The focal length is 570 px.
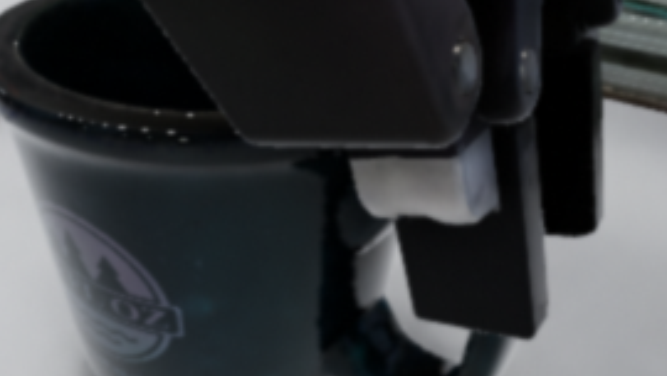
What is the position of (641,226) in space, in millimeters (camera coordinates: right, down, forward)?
(121, 17, 243)

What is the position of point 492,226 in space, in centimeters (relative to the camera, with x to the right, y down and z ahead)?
(2.3, 0.6, 8.7)

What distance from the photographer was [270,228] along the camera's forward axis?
106 millimetres

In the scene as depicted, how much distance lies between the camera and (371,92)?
5.4cm

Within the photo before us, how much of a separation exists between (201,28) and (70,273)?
8.8 centimetres

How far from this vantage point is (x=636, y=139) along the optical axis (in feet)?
1.005

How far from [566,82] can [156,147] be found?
0.074m

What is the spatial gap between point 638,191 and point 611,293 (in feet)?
0.250

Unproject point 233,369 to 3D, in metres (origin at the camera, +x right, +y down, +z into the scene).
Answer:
(-0.024, 0.042, 0.126)

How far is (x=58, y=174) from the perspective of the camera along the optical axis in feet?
0.339

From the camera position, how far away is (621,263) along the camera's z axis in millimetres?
221

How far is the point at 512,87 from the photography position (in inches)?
2.80

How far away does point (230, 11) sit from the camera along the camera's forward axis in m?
0.054

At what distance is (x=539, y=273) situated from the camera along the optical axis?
0.301 ft

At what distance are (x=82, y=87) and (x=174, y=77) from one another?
31mm

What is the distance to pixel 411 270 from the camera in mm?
100
